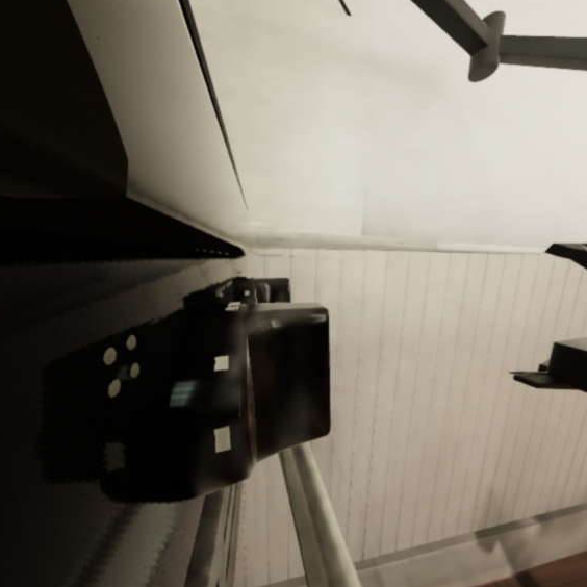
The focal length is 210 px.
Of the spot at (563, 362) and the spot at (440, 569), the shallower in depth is the spot at (563, 362).
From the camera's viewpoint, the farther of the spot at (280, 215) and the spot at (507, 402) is the spot at (507, 402).
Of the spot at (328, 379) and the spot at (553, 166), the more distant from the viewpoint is the spot at (553, 166).
